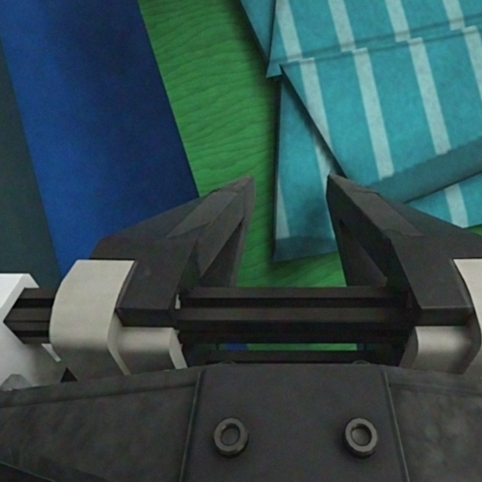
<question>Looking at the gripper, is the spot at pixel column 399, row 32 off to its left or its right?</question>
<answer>Right</answer>
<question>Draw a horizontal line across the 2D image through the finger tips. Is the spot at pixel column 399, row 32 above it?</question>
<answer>Yes</answer>
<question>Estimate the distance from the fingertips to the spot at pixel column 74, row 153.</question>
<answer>8.0 inches</answer>
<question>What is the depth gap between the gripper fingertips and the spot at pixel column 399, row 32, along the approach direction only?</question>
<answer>2.3 inches</answer>
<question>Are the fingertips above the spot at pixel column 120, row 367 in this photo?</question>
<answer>Yes</answer>
